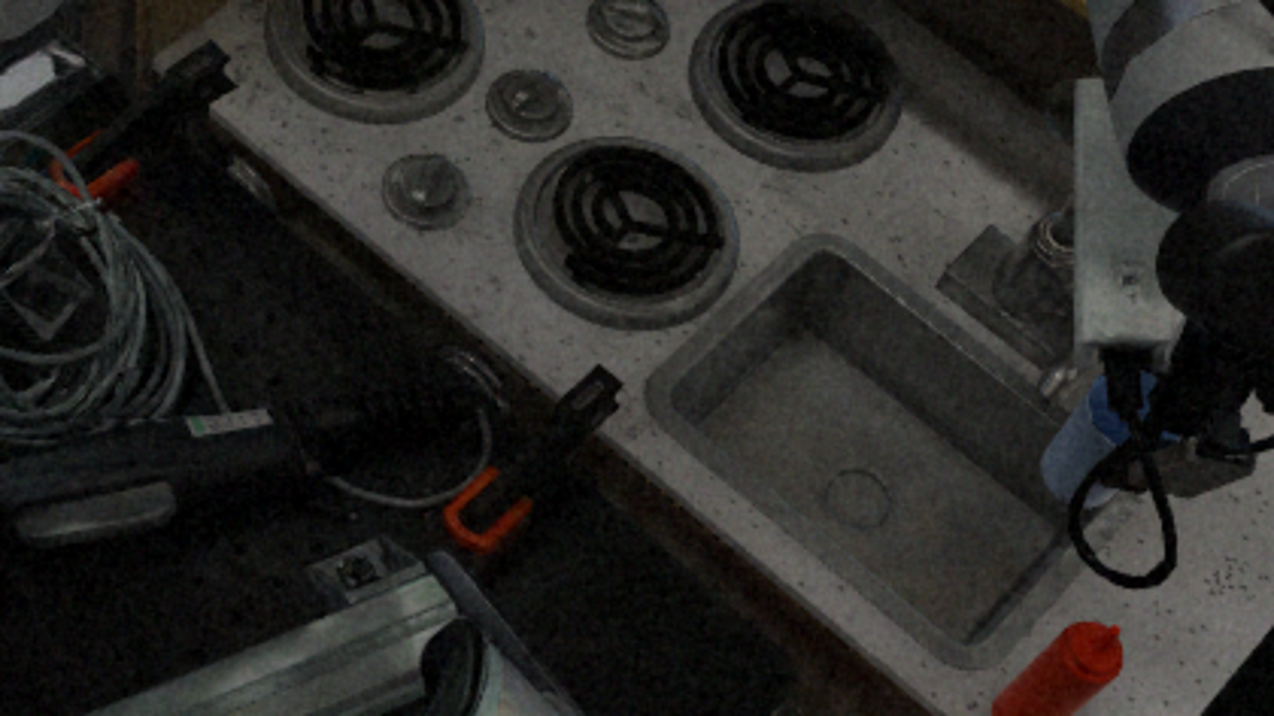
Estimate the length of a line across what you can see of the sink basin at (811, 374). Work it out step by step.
Real size ~ 25.3 cm
Edge pixels: (725, 304), (1066, 588)
Size in the image = sqrt((1066 - 725)**2 + (588 - 304)**2) = 444 px
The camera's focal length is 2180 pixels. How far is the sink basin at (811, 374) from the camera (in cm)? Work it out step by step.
Depth = focal length * real size / size in the image = 2180 * 25.3 / 444 = 124.2 cm
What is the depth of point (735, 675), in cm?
101.4
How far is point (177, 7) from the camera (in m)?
1.291
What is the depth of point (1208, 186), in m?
0.776
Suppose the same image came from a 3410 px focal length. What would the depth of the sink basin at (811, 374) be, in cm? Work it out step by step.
Depth = focal length * real size / size in the image = 3410 * 25.3 / 444 = 194.3 cm
